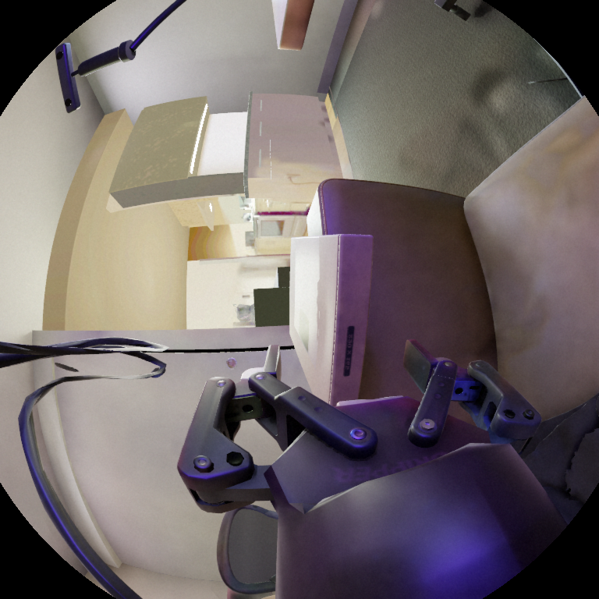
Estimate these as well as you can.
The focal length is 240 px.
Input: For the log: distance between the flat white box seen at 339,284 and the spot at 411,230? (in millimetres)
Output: 218
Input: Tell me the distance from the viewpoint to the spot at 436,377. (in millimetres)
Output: 93
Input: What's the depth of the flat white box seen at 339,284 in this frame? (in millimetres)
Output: 157
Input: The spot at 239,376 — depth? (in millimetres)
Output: 1391
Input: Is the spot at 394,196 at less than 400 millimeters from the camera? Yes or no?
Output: Yes.
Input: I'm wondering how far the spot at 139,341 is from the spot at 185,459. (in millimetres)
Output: 84
